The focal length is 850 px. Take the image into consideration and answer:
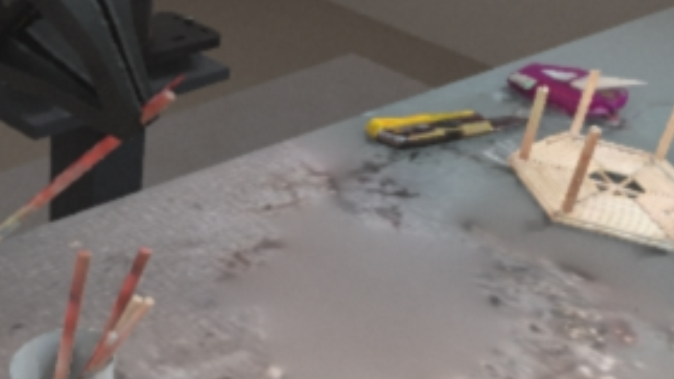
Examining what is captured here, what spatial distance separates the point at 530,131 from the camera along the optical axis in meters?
0.74

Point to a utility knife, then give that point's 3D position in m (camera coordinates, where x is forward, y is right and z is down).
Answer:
[431,124], at (0.781, 0.088, -0.060)

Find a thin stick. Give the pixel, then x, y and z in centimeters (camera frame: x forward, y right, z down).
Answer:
(105,146), at (35.1, -9.1, -1.7)

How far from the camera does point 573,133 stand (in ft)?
2.67

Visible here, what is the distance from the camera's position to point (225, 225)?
606 millimetres

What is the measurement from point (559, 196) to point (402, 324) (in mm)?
235

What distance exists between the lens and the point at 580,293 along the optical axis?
60.1cm

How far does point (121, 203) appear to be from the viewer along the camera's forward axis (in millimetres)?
609

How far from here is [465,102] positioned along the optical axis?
2.865ft

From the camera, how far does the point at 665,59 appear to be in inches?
44.61

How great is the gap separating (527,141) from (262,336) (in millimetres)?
344

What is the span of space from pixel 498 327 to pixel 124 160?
39.3 centimetres

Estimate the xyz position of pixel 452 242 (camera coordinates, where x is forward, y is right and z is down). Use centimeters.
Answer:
(63.3, 8.8, 4.0)

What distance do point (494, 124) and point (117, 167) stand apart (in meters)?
0.35

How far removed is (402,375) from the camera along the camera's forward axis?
1.634 ft

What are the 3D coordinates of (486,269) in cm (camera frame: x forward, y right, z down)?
(60.9, 10.9, 5.8)
